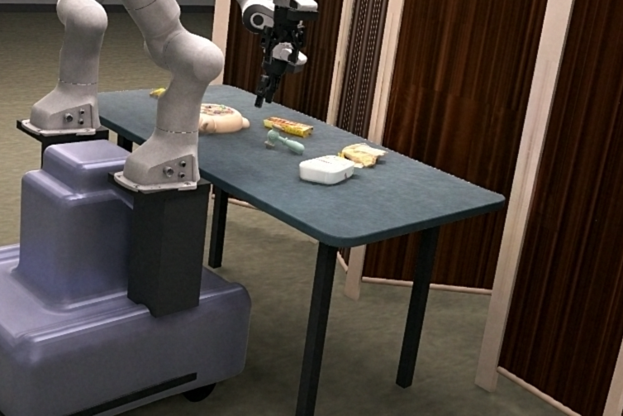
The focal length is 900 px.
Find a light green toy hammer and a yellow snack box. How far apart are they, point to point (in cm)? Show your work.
Light green toy hammer: at (296, 146), depth: about 279.5 cm
Yellow snack box: at (305, 129), depth: about 299.1 cm
Difference in the image plane: about 6.6 cm
Depth difference = 299.1 - 279.5 = 19.6 cm
Distance = sqrt(difference in the image plane^2 + depth difference^2) = sqrt(6.6^2 + 19.6^2) = 20.7 cm
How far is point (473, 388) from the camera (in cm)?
302.6
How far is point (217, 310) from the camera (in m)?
2.556
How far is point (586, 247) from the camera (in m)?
2.686
